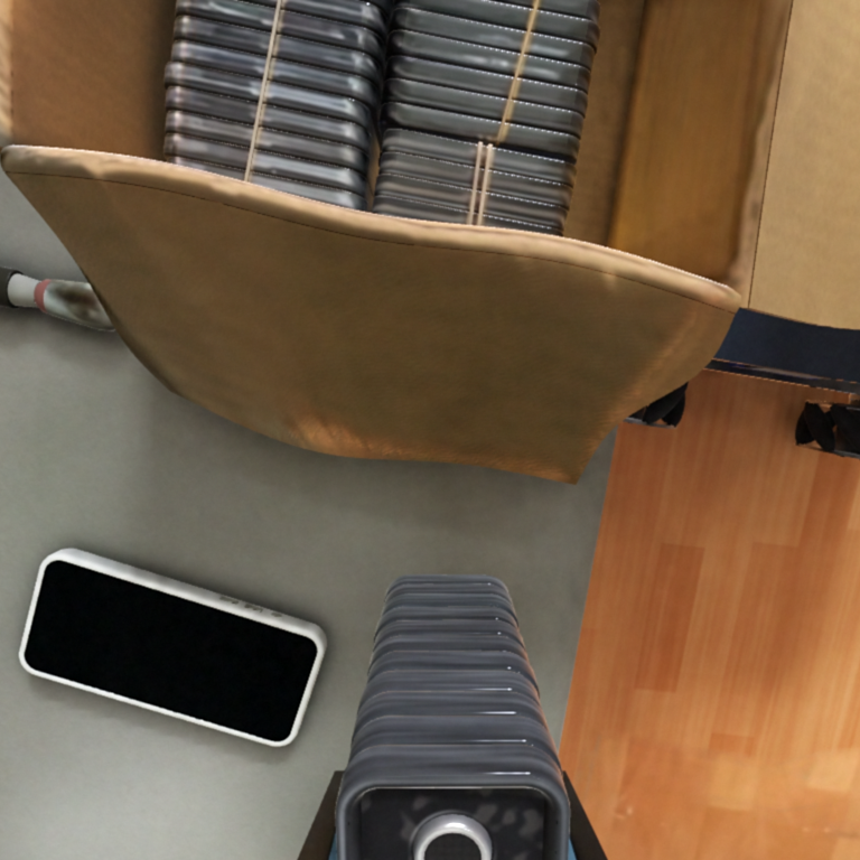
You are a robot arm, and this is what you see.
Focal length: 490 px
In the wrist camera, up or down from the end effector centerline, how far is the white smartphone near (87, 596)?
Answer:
Up by 1.2 cm.
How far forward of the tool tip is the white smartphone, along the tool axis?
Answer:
14.5 cm.
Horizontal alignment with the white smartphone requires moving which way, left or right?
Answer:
Left.
